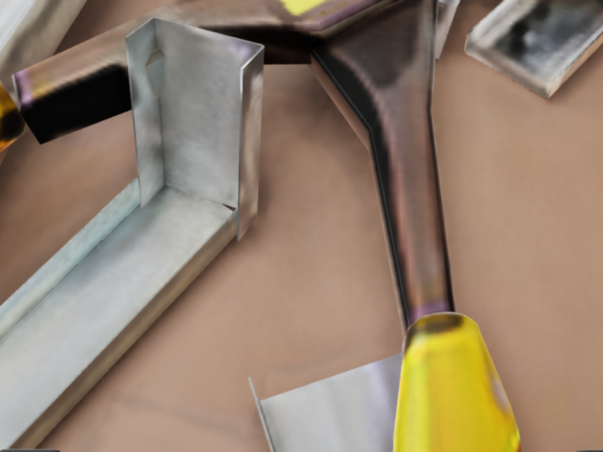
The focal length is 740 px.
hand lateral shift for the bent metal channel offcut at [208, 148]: Left: 2.8 cm
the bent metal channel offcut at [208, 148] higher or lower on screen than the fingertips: Higher
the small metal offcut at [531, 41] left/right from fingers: Right: 8.3 cm
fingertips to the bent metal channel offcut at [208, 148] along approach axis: 10.0 cm
